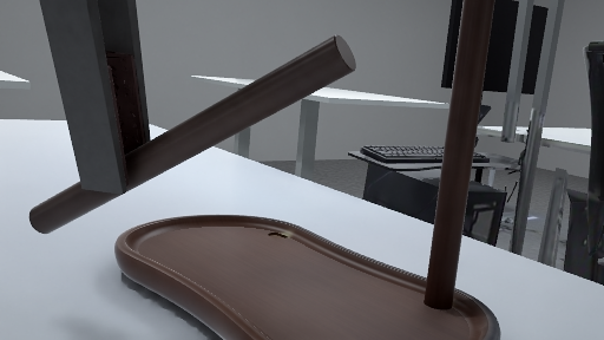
- the brown wooden dowel near (234,106) depth (from camera): 23.2 cm.
- depth reading for the spot at (483,185): 201.5 cm.
- distance the spot at (483,185) to the brown wooden dowel near (234,106): 189.7 cm.
- the spot at (21,83) camera range: 196.1 cm.
